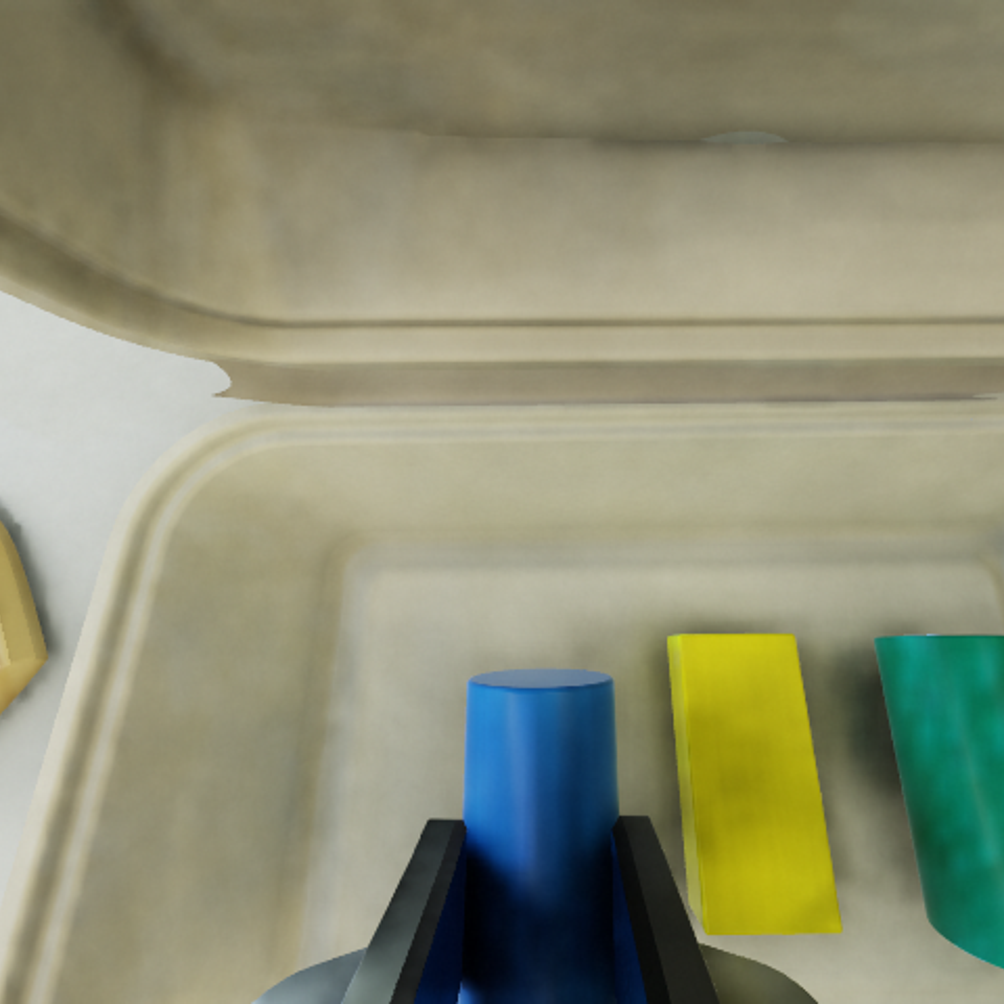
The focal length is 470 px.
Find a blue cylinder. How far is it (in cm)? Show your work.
Location: (561, 735)
Edge pixels: (466, 836), (610, 837)
Size in pixels = sqrt((610 - 466)**2 + (837 - 836)**2) = 144 px
Real size ~ 2.3 cm
Depth = focal length * real size / size in pixels = 470 * 2.3 / 144 = 7.5 cm
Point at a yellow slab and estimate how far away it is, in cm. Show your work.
Location: (758, 808)
Edge pixels: (679, 790), (817, 778)
Size in pixels = sqrt((817 - 679)**2 + (790 - 778)**2) = 139 px
Real size ~ 2.9 cm
Depth = focal length * real size / size in pixels = 470 * 2.9 / 139 = 9.8 cm
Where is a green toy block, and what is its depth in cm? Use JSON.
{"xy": [979, 751], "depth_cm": 9.0}
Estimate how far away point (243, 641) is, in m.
0.11
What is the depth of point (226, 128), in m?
0.07
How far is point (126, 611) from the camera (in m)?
0.09
